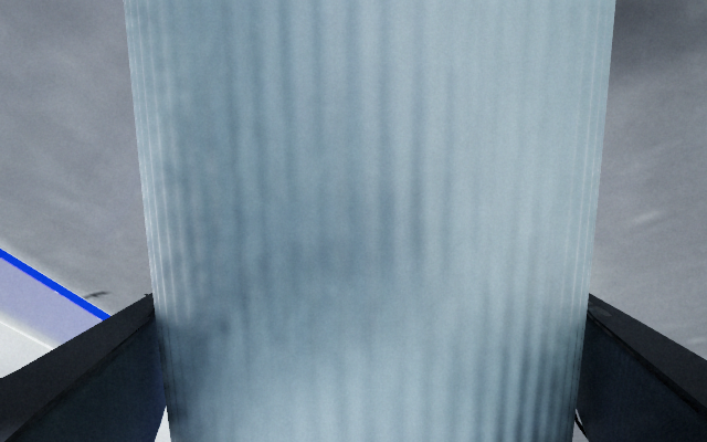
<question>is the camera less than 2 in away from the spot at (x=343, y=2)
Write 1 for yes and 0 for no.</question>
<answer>0</answer>
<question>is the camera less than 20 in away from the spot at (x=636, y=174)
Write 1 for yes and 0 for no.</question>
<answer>1</answer>
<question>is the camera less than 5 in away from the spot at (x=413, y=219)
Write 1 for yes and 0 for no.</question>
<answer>1</answer>
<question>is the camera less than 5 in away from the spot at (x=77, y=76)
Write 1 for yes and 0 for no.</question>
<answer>0</answer>
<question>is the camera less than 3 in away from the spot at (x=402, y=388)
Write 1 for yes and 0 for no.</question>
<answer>0</answer>
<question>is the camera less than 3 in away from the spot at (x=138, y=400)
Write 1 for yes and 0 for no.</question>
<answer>0</answer>
